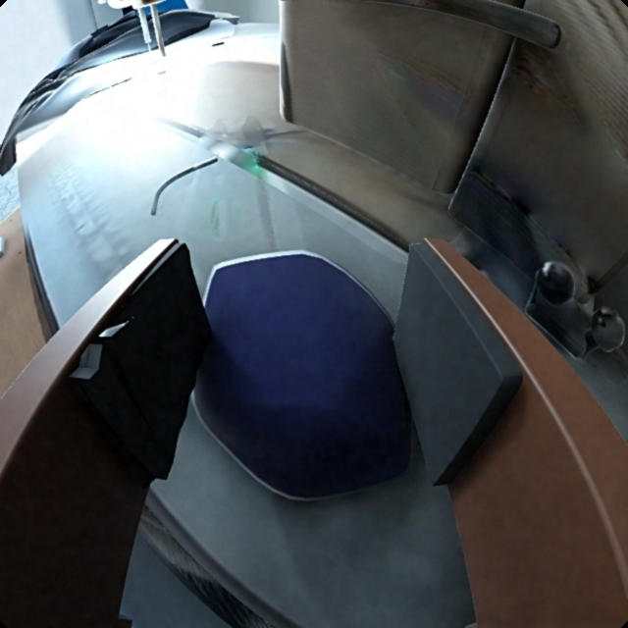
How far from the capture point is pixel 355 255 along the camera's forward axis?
0.099m

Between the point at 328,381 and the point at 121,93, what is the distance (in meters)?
0.350

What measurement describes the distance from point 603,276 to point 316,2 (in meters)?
0.158

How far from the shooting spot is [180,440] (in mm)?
69

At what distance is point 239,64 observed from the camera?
8.76 inches

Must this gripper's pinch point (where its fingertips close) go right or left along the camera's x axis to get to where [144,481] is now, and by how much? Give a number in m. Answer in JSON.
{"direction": "left", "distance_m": 0.023}

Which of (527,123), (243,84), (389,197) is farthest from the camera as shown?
(243,84)

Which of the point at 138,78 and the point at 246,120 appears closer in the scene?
the point at 246,120

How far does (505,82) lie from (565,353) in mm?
94

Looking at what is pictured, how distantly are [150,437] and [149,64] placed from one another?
413 millimetres

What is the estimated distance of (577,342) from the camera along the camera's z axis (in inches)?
3.09

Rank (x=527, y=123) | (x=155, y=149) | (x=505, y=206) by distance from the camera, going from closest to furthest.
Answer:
(x=527, y=123) < (x=505, y=206) < (x=155, y=149)

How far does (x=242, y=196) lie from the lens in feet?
0.373

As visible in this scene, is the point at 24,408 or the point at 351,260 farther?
the point at 351,260

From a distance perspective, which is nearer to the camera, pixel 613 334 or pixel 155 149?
pixel 613 334

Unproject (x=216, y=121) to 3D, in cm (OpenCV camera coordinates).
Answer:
(-5.9, -11.6, 15.0)

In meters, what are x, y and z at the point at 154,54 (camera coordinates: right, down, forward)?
(-0.224, -0.364, 0.270)

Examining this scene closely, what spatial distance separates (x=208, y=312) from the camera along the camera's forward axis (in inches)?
2.83

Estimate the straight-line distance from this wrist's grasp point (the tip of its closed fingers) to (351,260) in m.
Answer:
0.043

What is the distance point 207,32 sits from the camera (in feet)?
1.183

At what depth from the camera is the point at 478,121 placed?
0.085m

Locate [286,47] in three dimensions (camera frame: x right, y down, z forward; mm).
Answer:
(-14, -133, 109)

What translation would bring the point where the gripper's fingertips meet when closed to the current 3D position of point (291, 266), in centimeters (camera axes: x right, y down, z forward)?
(-0.3, -0.9, 1.6)

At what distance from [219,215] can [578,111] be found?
12.9cm

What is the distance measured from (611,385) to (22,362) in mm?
627

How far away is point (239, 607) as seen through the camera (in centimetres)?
7.1

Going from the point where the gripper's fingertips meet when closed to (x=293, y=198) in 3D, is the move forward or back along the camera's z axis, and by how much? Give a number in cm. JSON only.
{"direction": "forward", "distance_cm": 5.2}
